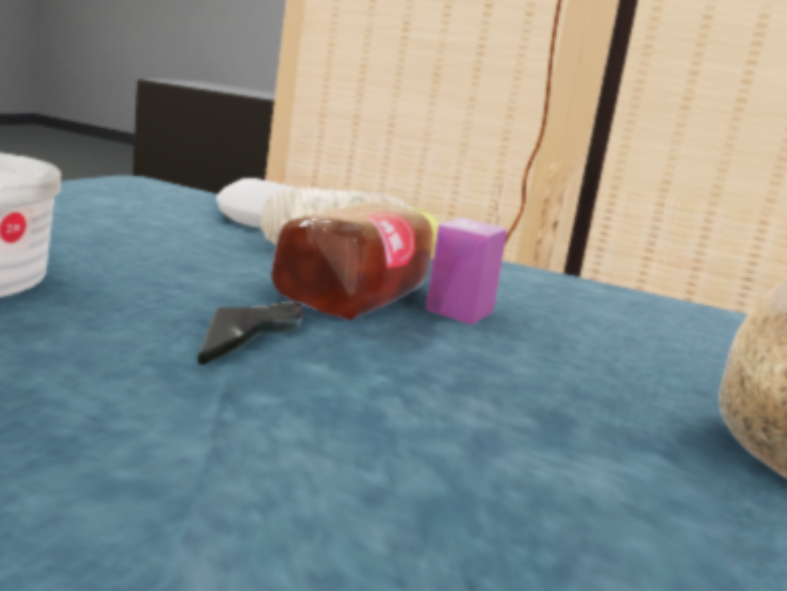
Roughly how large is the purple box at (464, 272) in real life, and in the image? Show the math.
True size ≈ 5.8 cm
Edges: (456, 319), (474, 220)
Size in pixels = √((474 − 456)² + (319 − 220)²) = 101 px
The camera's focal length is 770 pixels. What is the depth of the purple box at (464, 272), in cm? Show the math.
Depth = focal length × true size ÷ size in pixels = 770 × 5.8 ÷ 101 = 44.2 cm
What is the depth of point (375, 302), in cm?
42.9
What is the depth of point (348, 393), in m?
0.33
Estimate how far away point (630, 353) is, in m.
0.42
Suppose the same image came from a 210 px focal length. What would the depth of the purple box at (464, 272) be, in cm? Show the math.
Depth = focal length × true size ÷ size in pixels = 210 × 5.8 ÷ 101 = 12.1 cm
